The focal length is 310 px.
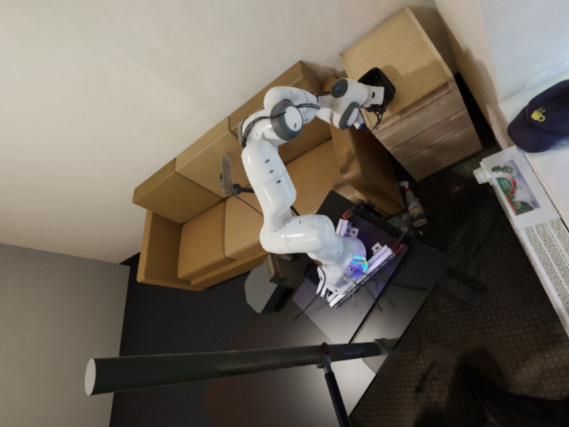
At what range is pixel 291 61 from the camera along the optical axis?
5.539 feet

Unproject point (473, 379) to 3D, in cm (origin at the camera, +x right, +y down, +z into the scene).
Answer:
(87.7, 76.7, 143.0)

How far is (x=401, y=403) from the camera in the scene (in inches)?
65.35

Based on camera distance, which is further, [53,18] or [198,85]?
[198,85]

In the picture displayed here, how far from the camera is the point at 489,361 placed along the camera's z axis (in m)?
1.461

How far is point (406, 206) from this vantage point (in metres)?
1.933

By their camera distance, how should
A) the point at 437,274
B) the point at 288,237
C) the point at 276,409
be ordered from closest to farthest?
the point at 288,237
the point at 437,274
the point at 276,409

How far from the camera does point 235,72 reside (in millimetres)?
1724

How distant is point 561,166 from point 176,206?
239.5 cm

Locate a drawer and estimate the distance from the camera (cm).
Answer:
[455, 122], 143.3 cm

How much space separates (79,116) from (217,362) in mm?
1930

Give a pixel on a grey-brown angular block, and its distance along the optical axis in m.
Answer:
(289, 273), 1.211 m

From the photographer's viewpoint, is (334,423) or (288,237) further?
(334,423)

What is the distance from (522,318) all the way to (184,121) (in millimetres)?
2142

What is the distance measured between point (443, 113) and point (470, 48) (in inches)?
11.65

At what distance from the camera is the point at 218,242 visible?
93.64 inches

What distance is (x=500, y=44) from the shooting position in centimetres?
81.6

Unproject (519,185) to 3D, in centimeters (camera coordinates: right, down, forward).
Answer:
(82.9, -9.8, 105.3)

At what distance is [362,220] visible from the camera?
124.8 centimetres
